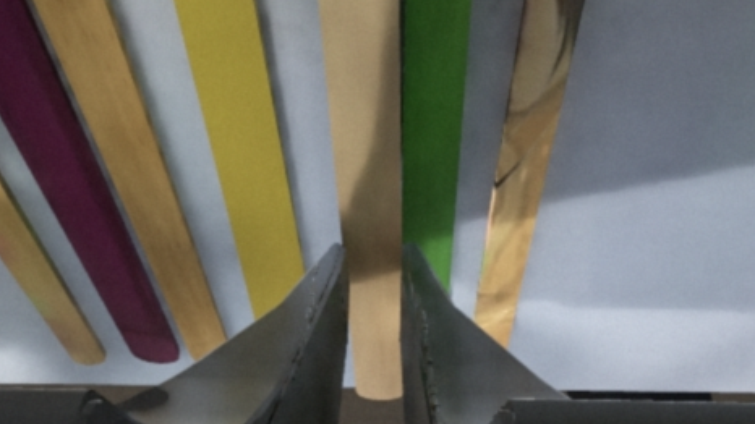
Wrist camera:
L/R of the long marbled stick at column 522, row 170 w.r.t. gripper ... right
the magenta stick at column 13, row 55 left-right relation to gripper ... left
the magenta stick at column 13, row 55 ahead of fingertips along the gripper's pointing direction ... 0.007 metres
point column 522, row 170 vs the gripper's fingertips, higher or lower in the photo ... higher
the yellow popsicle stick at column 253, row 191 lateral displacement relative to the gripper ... 0.023 metres to the left
